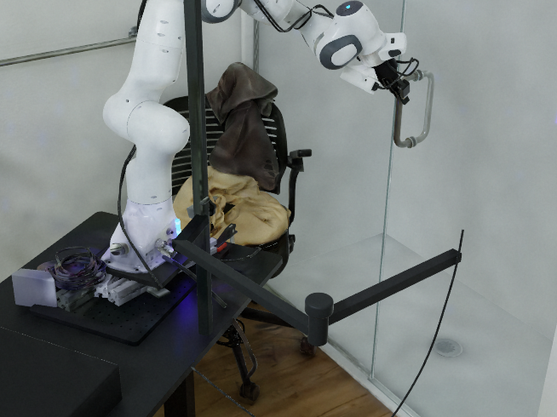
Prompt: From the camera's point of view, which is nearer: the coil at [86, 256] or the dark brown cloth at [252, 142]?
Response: coil

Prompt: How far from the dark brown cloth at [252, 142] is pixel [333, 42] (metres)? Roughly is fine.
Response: 0.8

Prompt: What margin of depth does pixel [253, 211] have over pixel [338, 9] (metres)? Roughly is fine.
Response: 0.7

